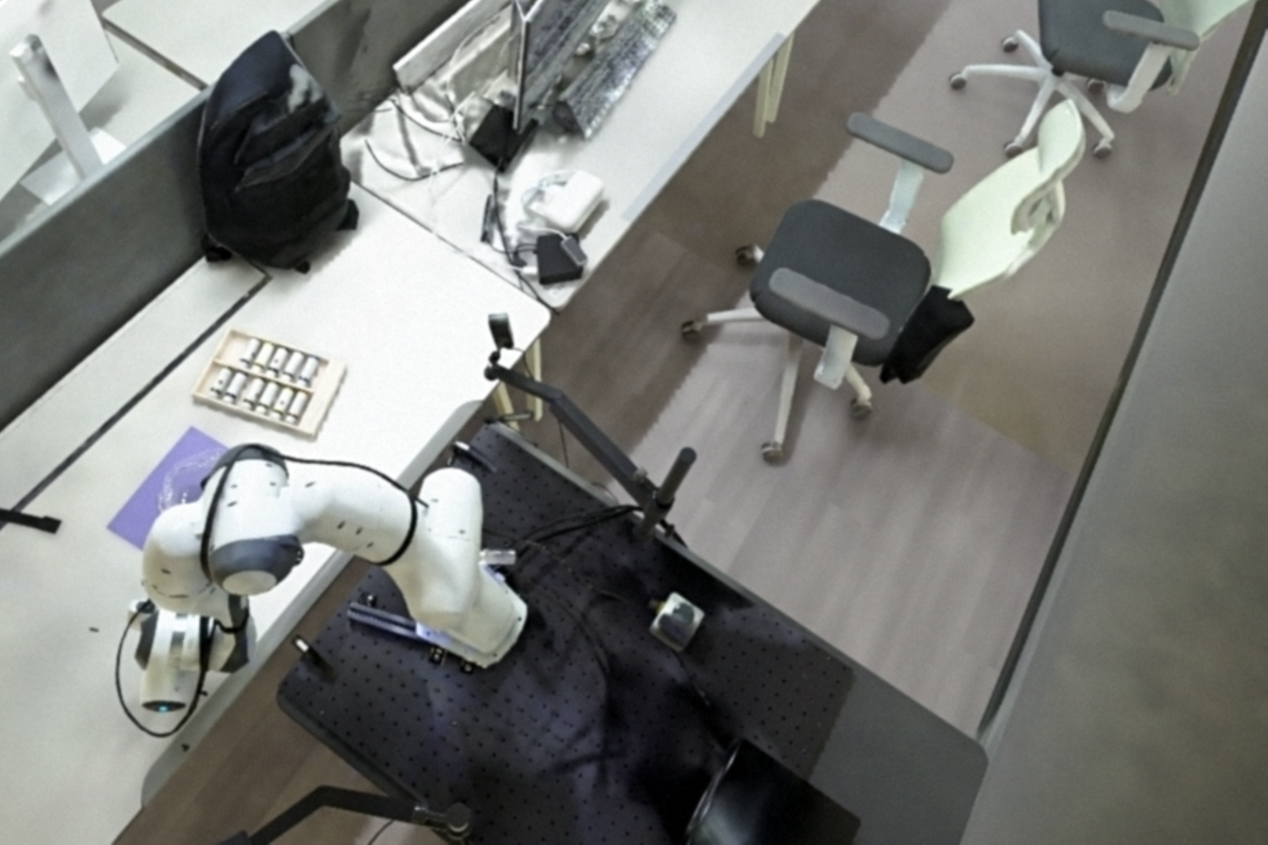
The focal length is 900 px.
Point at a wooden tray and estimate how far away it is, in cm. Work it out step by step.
Position in the image: (325, 376)
Edges: (210, 360), (330, 400)
Size in the image = √((330 − 210)² + (400 − 360)²) = 126 px
Real size ≈ 28.8 cm
Depth = focal length × real size / size in the image = 900 × 28.8 / 126 = 205.7 cm
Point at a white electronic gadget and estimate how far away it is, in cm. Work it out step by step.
Position in the image: (581, 197)
Edges: (539, 225), (583, 171)
Size in the image = √((583 − 539)² + (225 − 171)²) = 70 px
Real size ≈ 18.5 cm
Depth = focal length × real size / size in the image = 900 × 18.5 / 70 = 237.9 cm
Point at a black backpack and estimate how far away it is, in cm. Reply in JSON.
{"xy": [264, 97], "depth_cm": 187.2}
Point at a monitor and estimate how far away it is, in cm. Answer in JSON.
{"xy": [563, 6], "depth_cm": 223.0}
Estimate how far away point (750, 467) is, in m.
2.82
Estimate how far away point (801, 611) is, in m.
2.61
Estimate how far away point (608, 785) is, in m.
1.64
